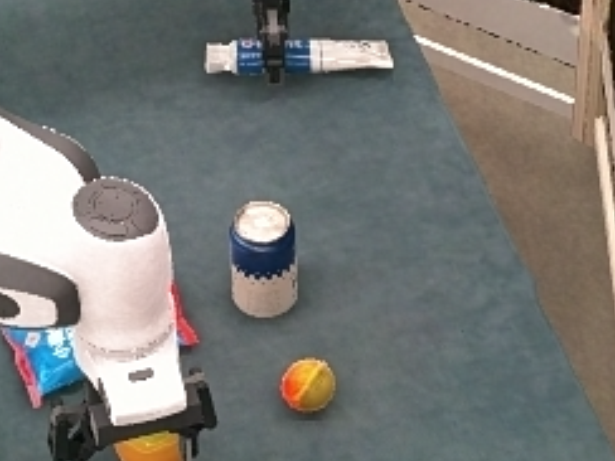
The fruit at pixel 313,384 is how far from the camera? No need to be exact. 10 feet.
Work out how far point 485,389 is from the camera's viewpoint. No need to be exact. 10 feet.
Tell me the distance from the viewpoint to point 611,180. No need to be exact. 14 feet.
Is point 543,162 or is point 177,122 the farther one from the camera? Point 543,162.
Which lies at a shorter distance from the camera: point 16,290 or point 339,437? Point 16,290.
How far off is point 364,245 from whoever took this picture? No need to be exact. 11 feet.
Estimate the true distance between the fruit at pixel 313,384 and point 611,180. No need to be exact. 4 feet.
